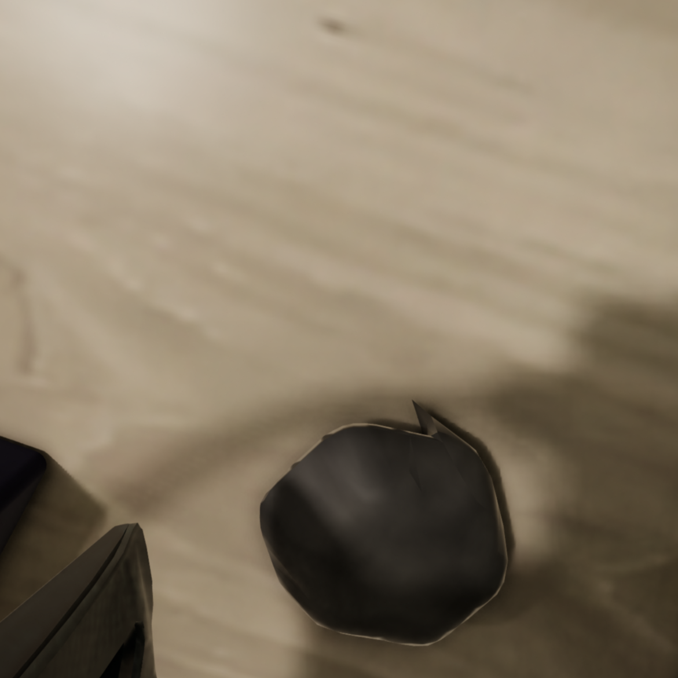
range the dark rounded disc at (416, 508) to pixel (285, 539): 1.1 in
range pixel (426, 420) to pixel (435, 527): 1.0 in
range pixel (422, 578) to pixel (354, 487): 0.9 in
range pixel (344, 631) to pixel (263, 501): 1.3 in
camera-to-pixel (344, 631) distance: 6.2 in
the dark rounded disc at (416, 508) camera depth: 5.9 in
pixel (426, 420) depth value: 6.5 in
